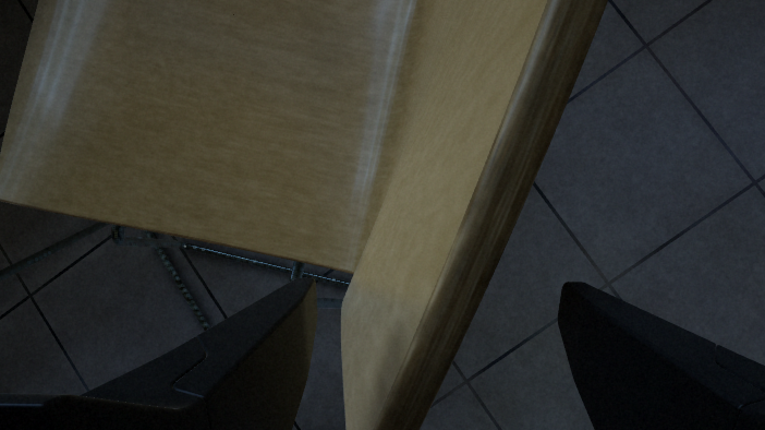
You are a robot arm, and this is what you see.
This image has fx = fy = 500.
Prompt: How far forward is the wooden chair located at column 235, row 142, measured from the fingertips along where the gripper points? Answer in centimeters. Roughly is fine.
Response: 39cm

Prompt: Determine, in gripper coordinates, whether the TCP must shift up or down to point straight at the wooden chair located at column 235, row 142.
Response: Down

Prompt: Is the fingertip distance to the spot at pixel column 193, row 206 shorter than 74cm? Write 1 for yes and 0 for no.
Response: 1

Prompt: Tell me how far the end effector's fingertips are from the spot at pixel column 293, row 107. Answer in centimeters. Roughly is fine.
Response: 42cm

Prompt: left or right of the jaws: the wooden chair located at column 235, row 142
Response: Left

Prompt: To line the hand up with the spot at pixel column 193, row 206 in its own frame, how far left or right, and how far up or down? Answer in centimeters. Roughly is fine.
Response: Left by 21cm / down by 10cm

